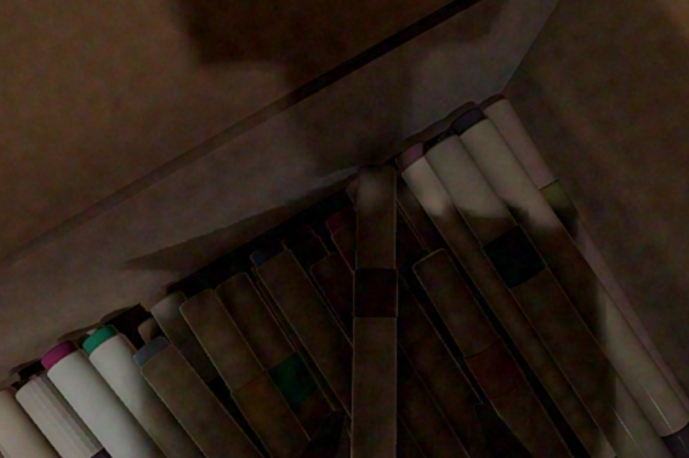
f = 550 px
Aiming the tool tip at the surface at (404,286) without moving forward requires 0.0 centimetres left and 0.8 centimetres up.
In the wrist camera frame, the gripper points at the surface at (85,456) by going down.
Seen from the wrist camera, the surface at (470,253) is offset from the fingertips by 1.5 centimetres right.
